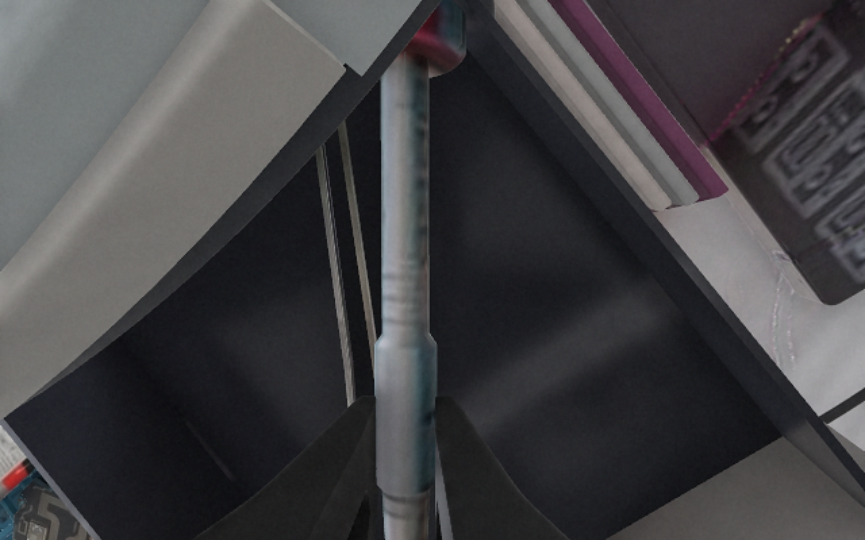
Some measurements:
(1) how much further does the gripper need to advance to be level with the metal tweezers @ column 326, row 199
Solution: about 1.3 in
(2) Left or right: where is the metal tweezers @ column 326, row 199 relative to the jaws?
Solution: left
